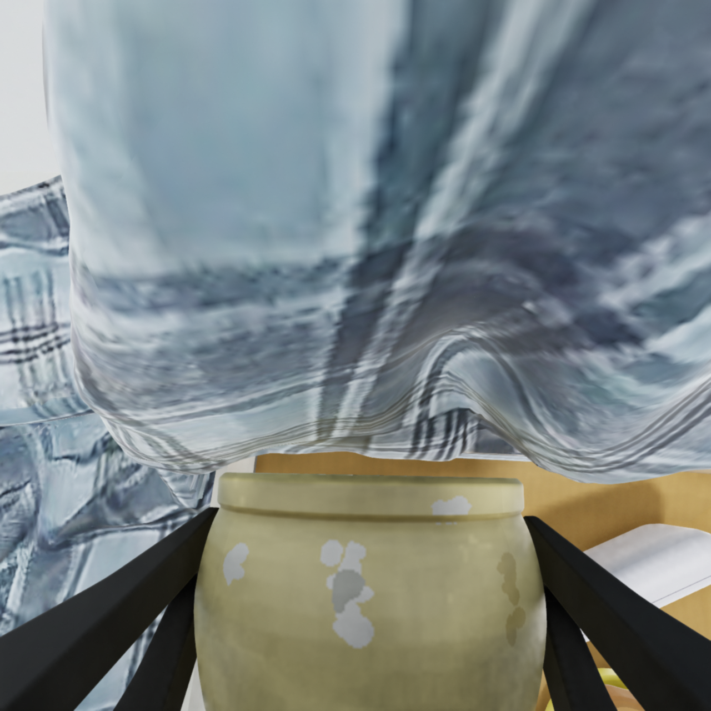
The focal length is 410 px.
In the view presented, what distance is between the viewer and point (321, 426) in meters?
0.098

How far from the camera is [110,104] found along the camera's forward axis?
0.022m

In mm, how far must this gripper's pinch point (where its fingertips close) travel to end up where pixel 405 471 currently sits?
98

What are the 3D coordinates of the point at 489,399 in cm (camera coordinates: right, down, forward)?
(3.0, 1.0, 9.3)

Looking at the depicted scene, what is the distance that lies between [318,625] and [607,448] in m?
0.054

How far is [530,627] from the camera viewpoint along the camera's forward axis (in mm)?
70

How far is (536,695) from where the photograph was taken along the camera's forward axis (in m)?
0.073

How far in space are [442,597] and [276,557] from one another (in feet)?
0.088

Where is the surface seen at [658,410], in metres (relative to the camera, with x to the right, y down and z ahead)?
(0.040, 0.007, 0.054)

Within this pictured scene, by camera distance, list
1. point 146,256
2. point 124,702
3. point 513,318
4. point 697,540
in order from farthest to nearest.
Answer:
1. point 697,540
2. point 124,702
3. point 513,318
4. point 146,256

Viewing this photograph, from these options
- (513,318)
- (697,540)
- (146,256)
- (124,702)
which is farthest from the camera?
(697,540)

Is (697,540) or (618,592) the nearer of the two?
(618,592)

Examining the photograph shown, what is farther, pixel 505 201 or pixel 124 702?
pixel 124 702

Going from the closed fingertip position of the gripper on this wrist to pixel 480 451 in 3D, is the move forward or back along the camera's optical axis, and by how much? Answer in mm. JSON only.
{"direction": "forward", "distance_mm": 54}

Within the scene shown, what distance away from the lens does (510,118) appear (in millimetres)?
23

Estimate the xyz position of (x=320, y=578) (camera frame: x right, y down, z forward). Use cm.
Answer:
(-0.5, 3.4, 6.4)

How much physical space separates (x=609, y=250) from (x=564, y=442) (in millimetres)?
50

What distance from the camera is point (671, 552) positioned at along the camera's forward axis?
6.08 inches

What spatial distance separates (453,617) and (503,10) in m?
0.071

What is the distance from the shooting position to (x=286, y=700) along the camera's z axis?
61mm

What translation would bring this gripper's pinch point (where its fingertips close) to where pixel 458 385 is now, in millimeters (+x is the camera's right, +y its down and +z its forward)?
(24, -37, 3)

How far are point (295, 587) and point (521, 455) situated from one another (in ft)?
0.413

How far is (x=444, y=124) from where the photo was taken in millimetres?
22

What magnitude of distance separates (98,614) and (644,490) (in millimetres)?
221

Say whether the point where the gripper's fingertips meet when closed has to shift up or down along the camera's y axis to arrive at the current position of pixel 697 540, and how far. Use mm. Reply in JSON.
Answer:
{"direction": "down", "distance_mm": 25}

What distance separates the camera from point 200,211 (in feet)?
0.085

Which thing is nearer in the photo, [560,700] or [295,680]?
[295,680]
